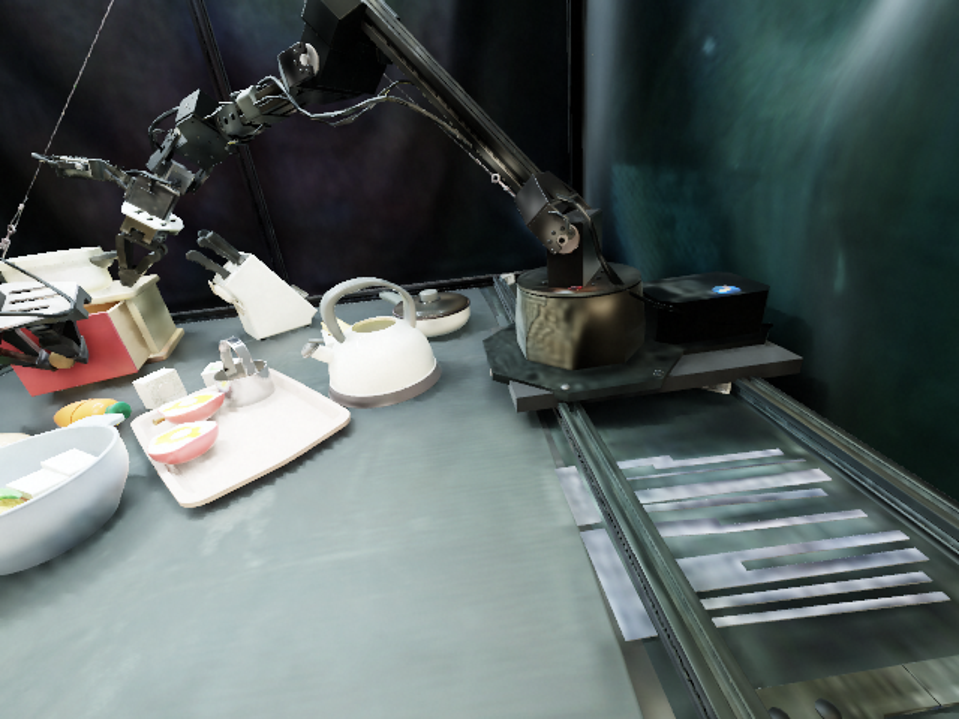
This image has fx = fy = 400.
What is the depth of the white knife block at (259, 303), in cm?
69.2
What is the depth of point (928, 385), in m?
0.271
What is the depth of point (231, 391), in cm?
43.8
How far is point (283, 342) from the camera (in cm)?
64.1
